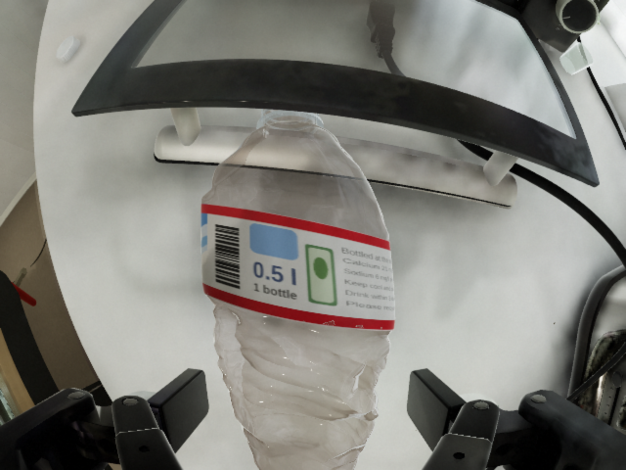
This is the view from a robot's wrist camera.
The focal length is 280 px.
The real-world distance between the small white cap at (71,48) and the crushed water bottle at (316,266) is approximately 308mm.
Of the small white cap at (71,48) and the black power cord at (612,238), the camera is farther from the small white cap.
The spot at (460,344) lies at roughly 143mm from the camera.
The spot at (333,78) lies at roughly 96mm from the camera.
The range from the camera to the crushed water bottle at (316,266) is 97mm.
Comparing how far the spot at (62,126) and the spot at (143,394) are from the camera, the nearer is the spot at (143,394).
